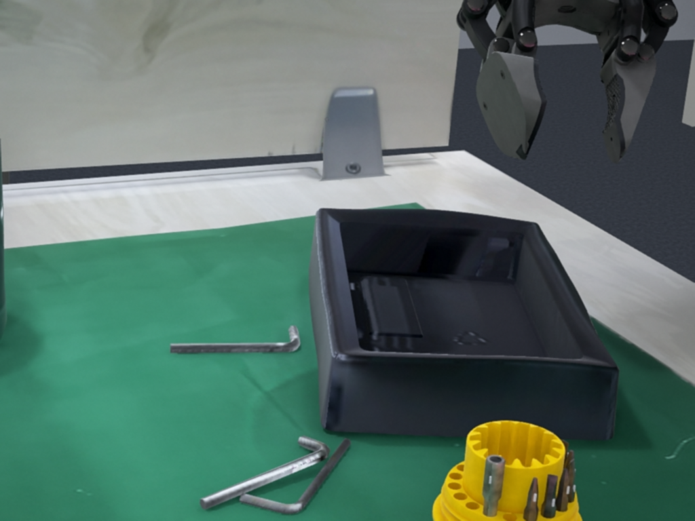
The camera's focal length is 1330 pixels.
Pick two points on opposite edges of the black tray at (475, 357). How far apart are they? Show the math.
True size ≈ 12.5 cm
Edge pixels: (311, 320), (593, 326)
Size in pixels = √((593 − 311)² + (326 − 320)²) = 282 px
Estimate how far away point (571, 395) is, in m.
0.54
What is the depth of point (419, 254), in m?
0.69
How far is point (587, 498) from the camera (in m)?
0.50
